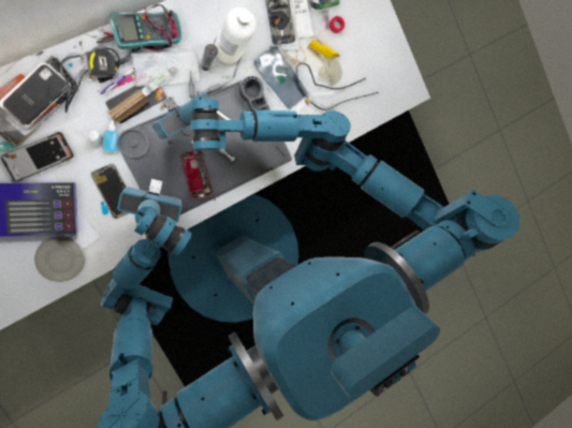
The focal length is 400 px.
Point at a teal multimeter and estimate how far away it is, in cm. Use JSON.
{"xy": [155, 30], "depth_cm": 110.6}
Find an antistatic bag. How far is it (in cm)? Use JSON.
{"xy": [280, 79], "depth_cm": 124.3}
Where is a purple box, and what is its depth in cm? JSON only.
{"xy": [53, 198], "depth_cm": 107.5}
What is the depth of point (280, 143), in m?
1.262
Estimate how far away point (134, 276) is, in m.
0.887
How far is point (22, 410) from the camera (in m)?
1.780
